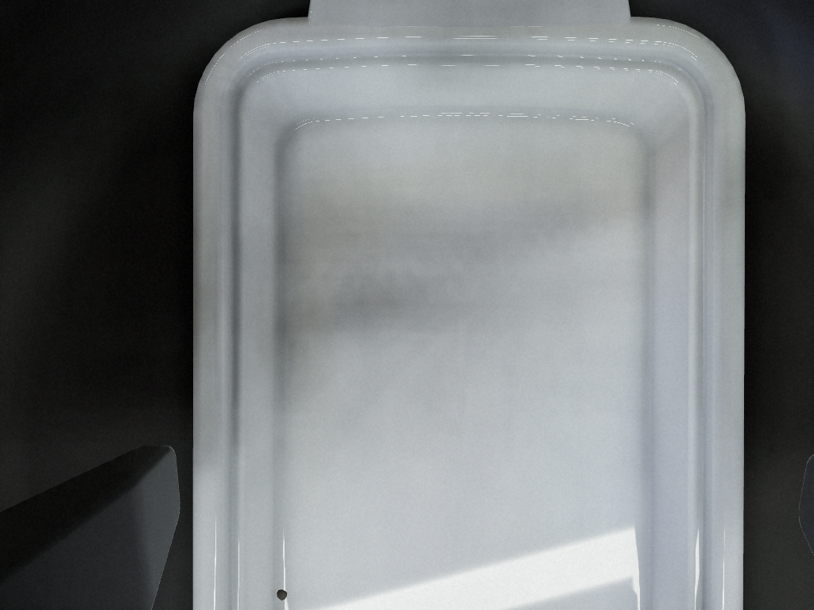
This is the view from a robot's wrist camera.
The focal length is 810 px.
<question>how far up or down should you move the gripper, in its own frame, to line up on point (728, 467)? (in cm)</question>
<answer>1.6 down</answer>
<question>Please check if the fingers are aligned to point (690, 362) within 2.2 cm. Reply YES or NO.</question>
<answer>NO.</answer>
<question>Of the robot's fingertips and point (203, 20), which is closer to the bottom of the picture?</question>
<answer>The robot's fingertips.</answer>
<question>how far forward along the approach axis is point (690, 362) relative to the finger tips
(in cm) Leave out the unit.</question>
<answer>4.6</answer>
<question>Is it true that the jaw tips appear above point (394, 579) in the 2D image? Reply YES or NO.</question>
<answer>YES.</answer>
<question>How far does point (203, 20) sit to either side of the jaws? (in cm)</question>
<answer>5.2 left</answer>
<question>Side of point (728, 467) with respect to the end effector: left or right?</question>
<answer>right</answer>
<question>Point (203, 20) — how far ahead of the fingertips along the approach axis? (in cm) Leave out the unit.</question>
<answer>7.5</answer>
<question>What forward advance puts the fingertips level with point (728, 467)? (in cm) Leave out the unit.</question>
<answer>3.5</answer>
